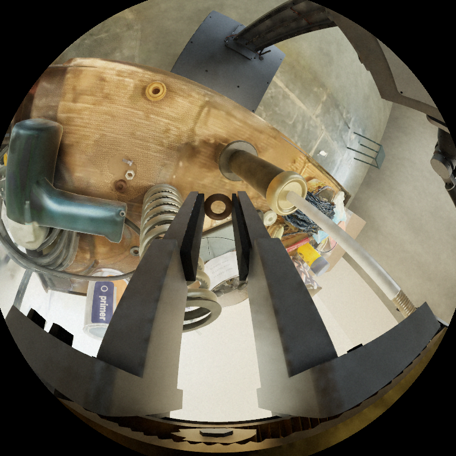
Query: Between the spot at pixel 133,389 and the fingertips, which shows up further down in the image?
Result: In the image, the spot at pixel 133,389 appears further down.
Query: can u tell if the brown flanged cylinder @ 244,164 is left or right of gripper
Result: I'd say right.
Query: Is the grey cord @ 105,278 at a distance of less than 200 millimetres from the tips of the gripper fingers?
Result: no
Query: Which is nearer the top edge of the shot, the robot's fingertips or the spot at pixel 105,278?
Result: The robot's fingertips are nearer the top of the shot than the spot at pixel 105,278.
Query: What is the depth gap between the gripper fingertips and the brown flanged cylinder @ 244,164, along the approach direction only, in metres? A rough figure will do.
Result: That'd be 0.10 metres.
